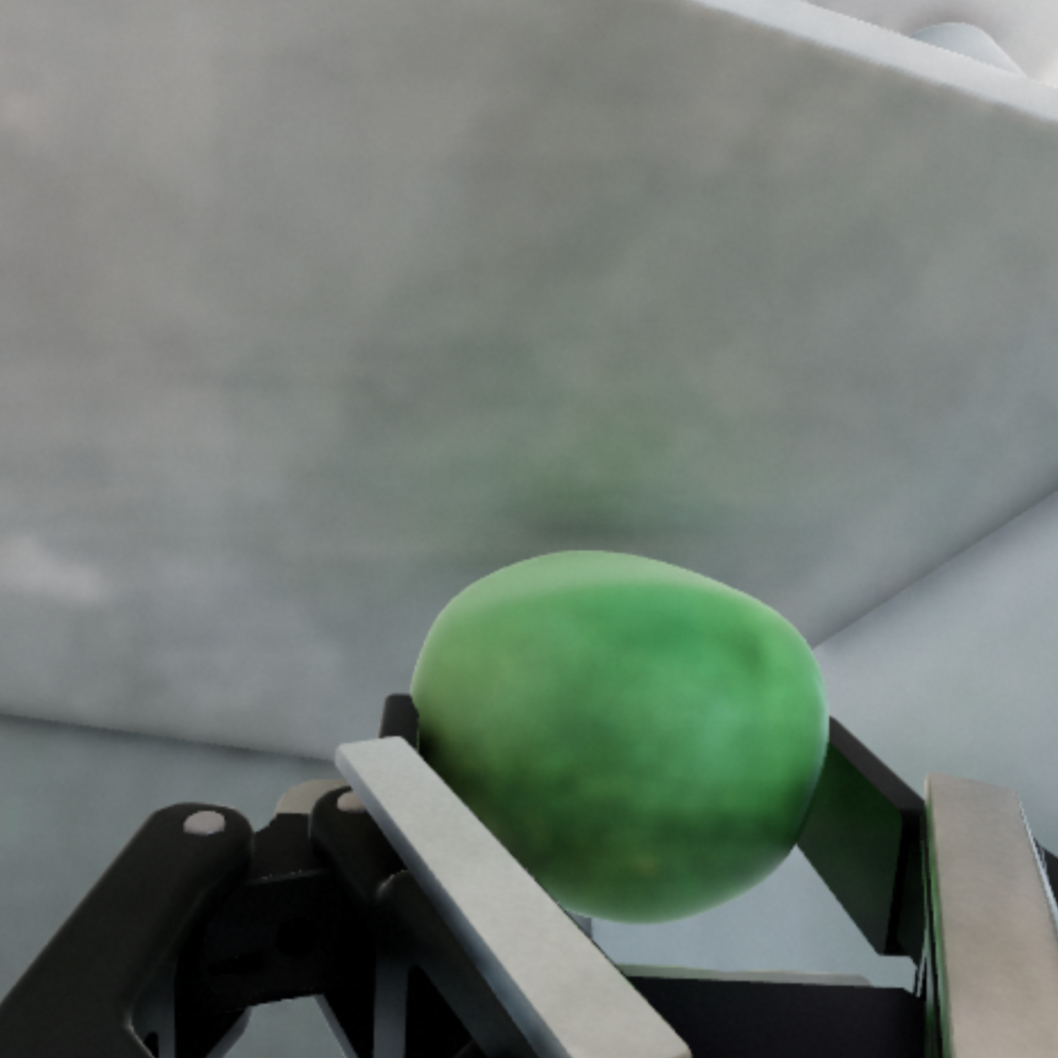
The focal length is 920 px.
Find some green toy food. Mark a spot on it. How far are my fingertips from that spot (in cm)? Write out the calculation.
Where the fingertips would meet: at (597, 742), depth ≈ 16.9 cm
Green toy food: at (687, 746), depth ≈ 12.7 cm
Ahead = object depth - fingertip depth = 12.7 - 16.9 = -4.2 cm
Right of the fingertips ≈ 0.5 cm
Down from the fingertips ≈ -1.0 cm
Distance = sqrt(ahead^2 + right^2 + down^2) = sqrt((-4.2)^2 + 0.5^2 + (-1.0)^2) = 4.3 cm
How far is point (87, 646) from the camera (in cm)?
25.5
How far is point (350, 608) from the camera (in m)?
0.227
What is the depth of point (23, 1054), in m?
0.075
